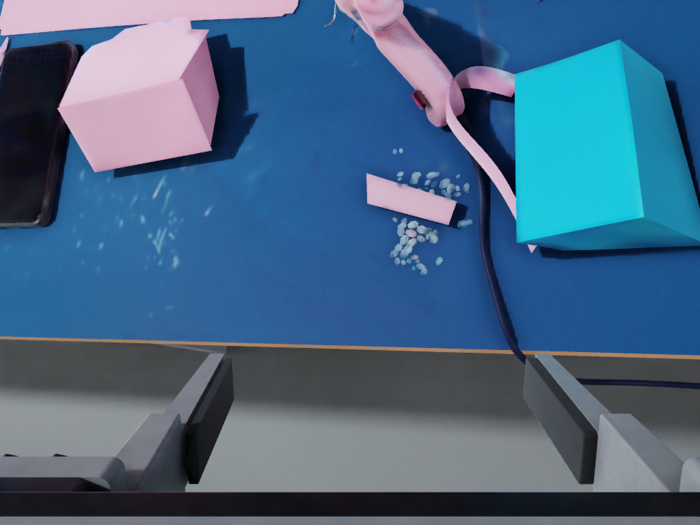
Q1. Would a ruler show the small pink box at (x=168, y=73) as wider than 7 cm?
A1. Yes.

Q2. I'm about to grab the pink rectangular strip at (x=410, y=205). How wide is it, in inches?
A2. 0.7 in.

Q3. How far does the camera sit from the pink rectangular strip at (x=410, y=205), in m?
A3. 0.402 m.

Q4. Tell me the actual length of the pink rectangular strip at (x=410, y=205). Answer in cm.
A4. 6.0 cm.

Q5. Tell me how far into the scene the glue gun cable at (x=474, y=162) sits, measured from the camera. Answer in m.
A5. 0.394 m.

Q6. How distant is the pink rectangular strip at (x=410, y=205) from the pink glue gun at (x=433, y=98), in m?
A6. 0.068 m.

